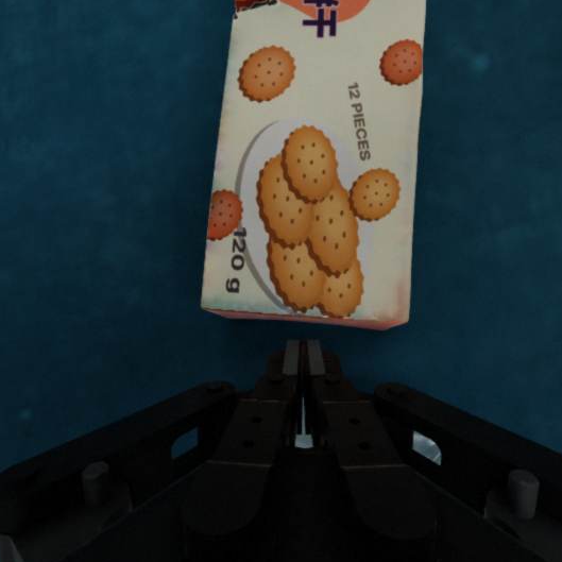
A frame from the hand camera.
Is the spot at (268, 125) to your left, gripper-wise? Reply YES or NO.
YES

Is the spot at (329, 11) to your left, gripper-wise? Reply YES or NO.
NO

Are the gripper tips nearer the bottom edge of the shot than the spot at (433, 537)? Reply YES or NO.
NO.

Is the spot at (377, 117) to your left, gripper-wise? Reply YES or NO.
NO

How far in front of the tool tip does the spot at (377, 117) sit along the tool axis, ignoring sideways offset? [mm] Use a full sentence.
The approach-axis offset between the TCP and the spot at (377, 117) is 30 millimetres.

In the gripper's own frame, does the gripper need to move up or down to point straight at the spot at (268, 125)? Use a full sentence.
To aim directly at the spot at (268, 125), the end effector must shift, in its own frame, up.

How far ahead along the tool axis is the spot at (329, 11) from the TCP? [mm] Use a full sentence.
Moving straight along its axis, the tool tip reaches the level of the spot at (329, 11) after 46 millimetres.

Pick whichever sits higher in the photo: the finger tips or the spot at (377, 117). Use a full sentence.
The spot at (377, 117) is higher in the photo.

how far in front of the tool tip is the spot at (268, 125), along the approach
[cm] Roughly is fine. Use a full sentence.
Depth-wise, along the approach, the spot at (268, 125) lies in front of the fingers by 3 centimetres.

